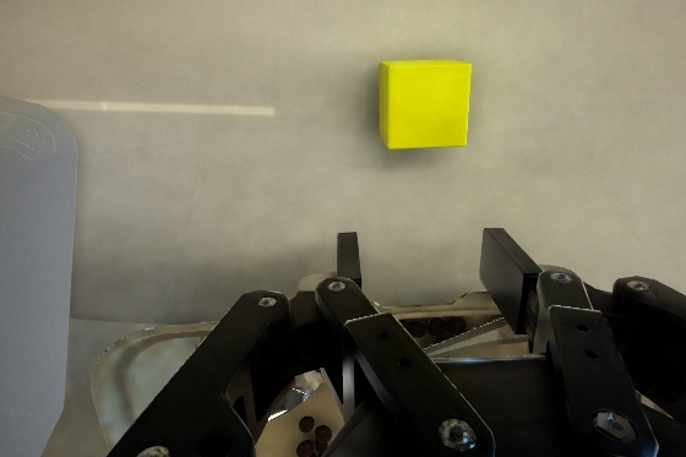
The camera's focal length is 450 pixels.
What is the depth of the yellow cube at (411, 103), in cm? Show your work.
Real size ≈ 3.2 cm
Edge pixels: (379, 105), (468, 102)
Size in the image = √((468 − 379)² + (105 − 102)²) = 89 px
Distance from the camera = focal length × real size ÷ size in the image = 450 × 3.2 ÷ 89 = 16.2 cm
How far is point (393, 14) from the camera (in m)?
0.17
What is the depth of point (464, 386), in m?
0.09
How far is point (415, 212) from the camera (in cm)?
19.4
